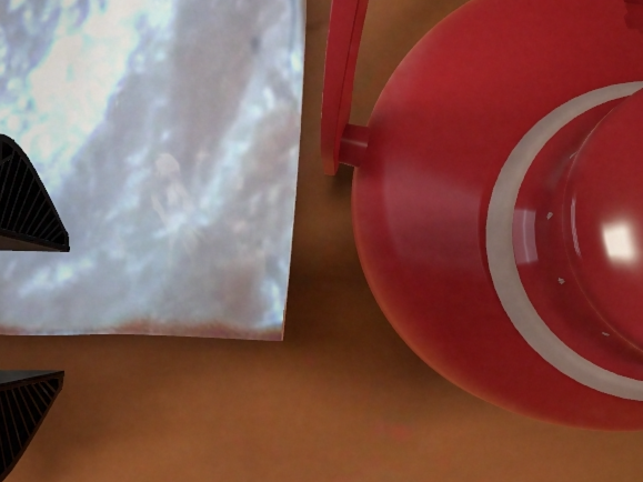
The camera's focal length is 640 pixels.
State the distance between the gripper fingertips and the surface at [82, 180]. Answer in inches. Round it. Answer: 2 inches.
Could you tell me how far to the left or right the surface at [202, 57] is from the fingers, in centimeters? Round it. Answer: Right: 5 centimeters.
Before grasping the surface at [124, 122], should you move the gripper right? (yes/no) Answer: Yes.
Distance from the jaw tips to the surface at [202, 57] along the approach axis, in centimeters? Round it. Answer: 1 centimeter.
